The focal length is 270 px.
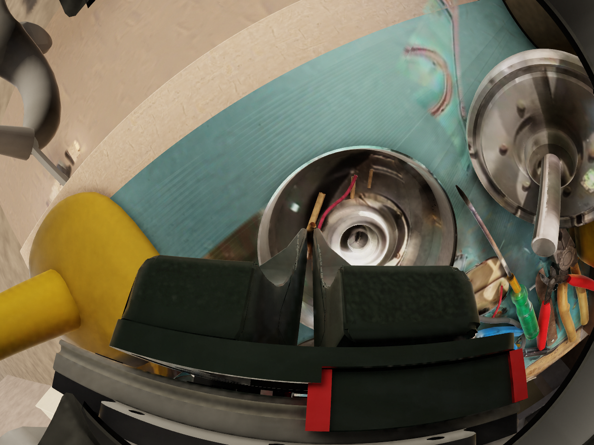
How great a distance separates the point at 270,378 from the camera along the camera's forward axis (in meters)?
0.027

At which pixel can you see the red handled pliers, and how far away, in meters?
(587,281), 0.160 meters

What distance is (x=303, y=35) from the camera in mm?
159

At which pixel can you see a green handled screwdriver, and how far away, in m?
[526,305], 0.182 m

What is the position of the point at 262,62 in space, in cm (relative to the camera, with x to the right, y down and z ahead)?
(-2.4, -11.3, 16.7)

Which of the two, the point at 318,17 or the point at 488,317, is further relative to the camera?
the point at 488,317

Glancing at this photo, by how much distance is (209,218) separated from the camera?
20.0 cm

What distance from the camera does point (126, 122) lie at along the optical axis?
0.186m

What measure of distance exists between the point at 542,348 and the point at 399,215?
26.1cm

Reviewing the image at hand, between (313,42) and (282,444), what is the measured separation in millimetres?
205

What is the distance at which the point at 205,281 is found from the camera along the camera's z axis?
0.035 m

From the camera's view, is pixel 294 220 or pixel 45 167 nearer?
pixel 294 220

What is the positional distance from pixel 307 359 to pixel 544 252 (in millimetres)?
112

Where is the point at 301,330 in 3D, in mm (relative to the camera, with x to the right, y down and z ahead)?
(4, 93, 221)

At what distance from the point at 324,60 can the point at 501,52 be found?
0.149 metres

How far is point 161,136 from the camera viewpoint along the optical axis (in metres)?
0.187

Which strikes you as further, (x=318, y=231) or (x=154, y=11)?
(x=154, y=11)

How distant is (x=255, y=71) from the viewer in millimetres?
170

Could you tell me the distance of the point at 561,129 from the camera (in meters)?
0.094
